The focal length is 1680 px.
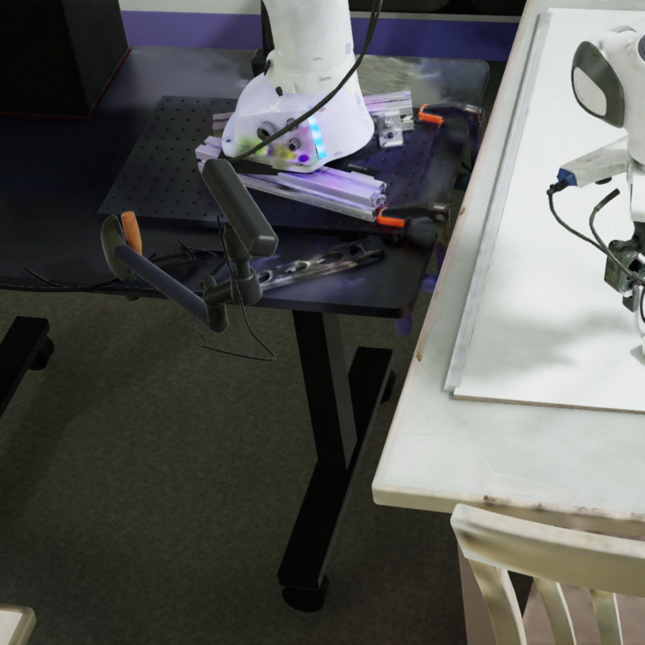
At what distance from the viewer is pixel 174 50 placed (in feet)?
9.163

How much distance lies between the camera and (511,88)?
2548 mm

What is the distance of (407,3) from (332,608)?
1.332 metres

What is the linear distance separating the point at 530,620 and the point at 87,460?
1201mm

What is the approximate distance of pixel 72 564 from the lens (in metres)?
2.947

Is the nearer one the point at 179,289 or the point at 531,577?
the point at 179,289

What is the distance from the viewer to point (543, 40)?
102.91 inches

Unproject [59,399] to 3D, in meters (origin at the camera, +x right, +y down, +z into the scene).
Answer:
(-0.513, 0.151, 3.271)

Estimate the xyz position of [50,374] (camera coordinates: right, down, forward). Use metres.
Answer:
(-0.540, 0.103, 3.329)

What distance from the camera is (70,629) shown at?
283.7 cm

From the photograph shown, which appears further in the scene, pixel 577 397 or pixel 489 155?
pixel 489 155

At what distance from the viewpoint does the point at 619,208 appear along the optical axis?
2.290 meters

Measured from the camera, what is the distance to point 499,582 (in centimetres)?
183.7

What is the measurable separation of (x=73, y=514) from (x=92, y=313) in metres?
0.557

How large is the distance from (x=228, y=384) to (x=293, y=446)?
22.4cm

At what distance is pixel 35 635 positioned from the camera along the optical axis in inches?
111.64

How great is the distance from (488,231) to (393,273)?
14.1 cm

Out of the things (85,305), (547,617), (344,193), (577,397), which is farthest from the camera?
(85,305)

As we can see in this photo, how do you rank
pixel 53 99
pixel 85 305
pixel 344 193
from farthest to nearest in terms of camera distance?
pixel 85 305 > pixel 53 99 > pixel 344 193

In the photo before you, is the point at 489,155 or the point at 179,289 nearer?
the point at 179,289

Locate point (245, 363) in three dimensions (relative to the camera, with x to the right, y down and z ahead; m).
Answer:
(-0.151, 0.080, 3.286)

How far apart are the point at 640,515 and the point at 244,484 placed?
1262mm

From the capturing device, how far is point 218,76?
8.916ft
